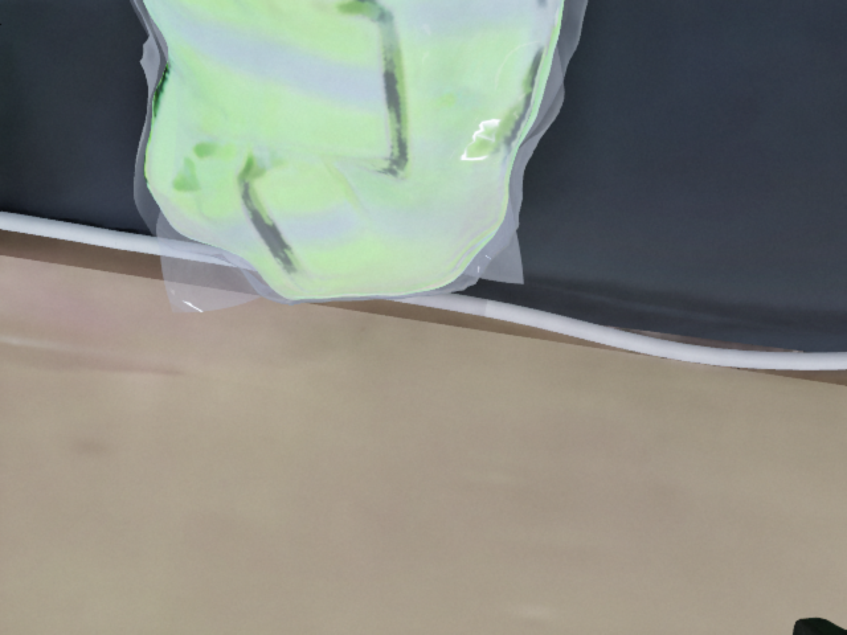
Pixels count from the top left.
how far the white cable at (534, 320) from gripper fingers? 9.3in
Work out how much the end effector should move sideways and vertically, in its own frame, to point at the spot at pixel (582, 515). 2.7in to the right / 4.7in down
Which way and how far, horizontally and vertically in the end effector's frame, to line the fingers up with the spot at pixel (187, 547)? 2.4in to the left / 4.5in down
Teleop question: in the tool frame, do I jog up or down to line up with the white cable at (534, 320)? down
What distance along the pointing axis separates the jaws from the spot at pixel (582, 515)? 8.1in
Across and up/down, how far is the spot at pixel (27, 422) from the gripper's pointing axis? 4.5in to the left / 3.2in down
